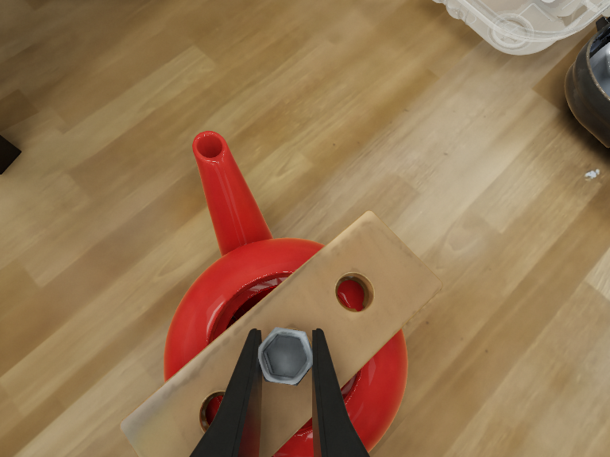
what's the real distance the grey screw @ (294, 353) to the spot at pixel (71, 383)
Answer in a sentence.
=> A string stretched from the grey screw @ (294, 353) to the spot at pixel (71, 383) would measure 171 mm.
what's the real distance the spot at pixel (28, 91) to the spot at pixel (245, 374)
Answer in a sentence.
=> A string stretched from the spot at pixel (28, 91) to the spot at pixel (245, 374) would measure 288 mm.
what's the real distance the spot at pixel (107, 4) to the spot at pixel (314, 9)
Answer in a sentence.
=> A string stretched from the spot at pixel (107, 4) to the spot at pixel (314, 9) would measure 161 mm.
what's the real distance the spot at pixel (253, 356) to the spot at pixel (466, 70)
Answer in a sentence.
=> A string stretched from the spot at pixel (253, 356) to the spot at pixel (466, 70) would measure 282 mm.
